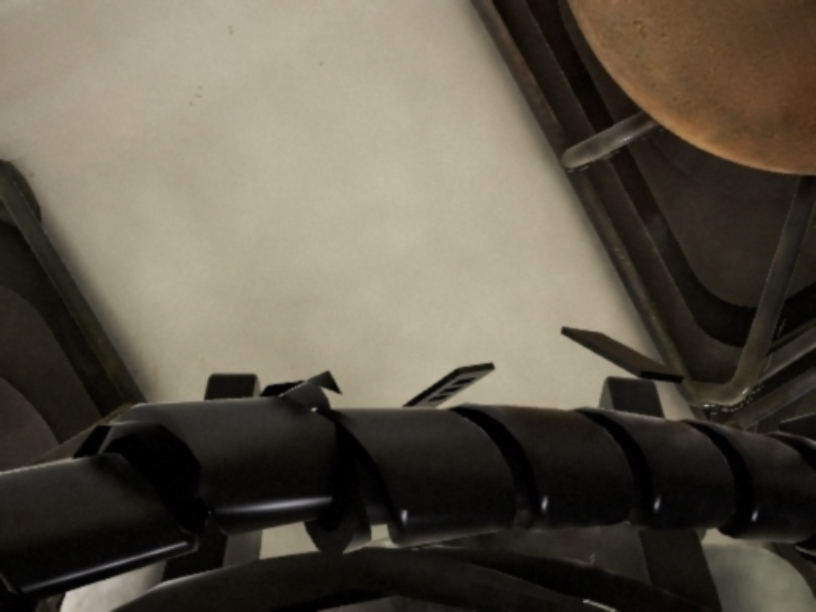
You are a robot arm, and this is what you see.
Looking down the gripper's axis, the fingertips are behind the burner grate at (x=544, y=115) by 181 mm.
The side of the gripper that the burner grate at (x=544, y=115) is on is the right.
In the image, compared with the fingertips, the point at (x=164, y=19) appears higher.
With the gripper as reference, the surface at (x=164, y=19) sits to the left.
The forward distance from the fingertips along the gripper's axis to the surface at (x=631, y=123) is 154 mm.
